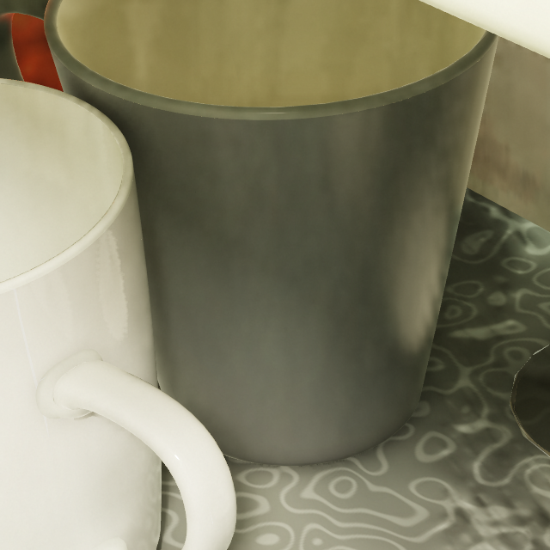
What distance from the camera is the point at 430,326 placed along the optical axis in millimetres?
460

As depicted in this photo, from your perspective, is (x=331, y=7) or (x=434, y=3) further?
(x=331, y=7)

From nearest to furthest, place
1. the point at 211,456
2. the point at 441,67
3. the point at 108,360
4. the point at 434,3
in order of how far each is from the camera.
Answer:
the point at 434,3 → the point at 211,456 → the point at 108,360 → the point at 441,67

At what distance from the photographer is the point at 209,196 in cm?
40.8

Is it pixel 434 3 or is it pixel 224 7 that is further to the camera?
pixel 224 7

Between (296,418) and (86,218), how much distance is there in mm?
67

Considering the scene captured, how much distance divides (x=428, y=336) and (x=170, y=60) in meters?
0.089

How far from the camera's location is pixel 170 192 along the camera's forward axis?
1.352 ft

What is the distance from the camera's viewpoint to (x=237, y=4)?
479 mm

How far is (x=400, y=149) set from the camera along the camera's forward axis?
1.334 feet

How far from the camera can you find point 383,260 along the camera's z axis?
1.397ft

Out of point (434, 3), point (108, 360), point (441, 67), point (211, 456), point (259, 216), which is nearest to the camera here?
point (434, 3)

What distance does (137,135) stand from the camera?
1.332 feet

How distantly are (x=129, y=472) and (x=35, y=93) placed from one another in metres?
0.080

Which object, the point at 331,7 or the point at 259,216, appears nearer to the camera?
the point at 259,216

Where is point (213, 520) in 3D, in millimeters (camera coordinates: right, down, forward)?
(-11, 43, 357)

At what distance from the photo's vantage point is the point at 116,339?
1.256 feet

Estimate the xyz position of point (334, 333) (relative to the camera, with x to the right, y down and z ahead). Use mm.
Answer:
(13, 13, 434)

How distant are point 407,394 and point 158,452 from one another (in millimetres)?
124

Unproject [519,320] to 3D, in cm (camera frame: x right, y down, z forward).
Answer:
(6.1, 1.1, 50.8)

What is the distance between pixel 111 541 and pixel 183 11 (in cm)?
13.5

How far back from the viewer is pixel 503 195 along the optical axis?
0.550 meters

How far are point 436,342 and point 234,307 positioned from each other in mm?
88
